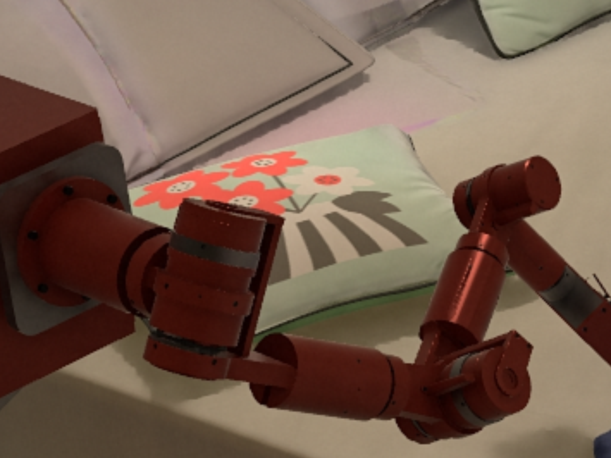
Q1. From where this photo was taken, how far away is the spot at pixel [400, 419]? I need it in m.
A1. Around 3.58 metres.

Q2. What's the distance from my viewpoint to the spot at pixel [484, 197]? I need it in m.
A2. Looks like 3.74 metres.

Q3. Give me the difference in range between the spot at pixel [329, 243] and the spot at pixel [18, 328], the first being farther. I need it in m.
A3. About 0.73 metres.

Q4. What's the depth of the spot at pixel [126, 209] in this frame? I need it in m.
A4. Its depth is about 3.53 metres.

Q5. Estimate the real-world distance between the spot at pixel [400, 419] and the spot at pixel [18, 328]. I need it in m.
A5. Roughly 0.37 metres.

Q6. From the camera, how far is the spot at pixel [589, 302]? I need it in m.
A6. Estimated at 3.79 metres.

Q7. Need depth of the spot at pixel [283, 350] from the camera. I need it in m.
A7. Estimated at 3.42 metres.

